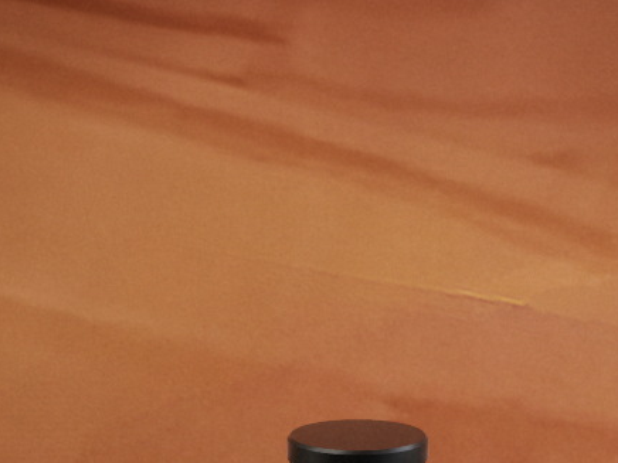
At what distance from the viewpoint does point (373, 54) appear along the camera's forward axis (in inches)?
9.38

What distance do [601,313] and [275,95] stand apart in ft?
0.306

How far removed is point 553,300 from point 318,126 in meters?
0.070

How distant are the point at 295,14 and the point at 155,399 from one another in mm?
99

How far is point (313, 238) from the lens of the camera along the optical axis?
238mm

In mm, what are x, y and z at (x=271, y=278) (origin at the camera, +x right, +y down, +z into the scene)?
(-9, 11, 238)

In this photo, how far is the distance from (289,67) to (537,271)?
0.077m

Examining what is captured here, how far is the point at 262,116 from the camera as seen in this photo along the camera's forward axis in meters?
0.240

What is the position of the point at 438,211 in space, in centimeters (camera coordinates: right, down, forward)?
(3.1, -0.5, 23.5)

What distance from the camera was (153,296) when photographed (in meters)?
0.241

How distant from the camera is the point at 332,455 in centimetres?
14.0

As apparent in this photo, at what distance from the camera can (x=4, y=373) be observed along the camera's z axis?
0.243 meters

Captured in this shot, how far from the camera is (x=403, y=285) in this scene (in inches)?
9.25

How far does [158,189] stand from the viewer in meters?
0.242

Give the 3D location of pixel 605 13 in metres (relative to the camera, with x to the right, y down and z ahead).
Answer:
(0.070, -0.052, 0.233)

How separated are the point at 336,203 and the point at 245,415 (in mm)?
55

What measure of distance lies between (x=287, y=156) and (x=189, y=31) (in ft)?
0.126

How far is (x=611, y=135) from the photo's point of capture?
232 millimetres
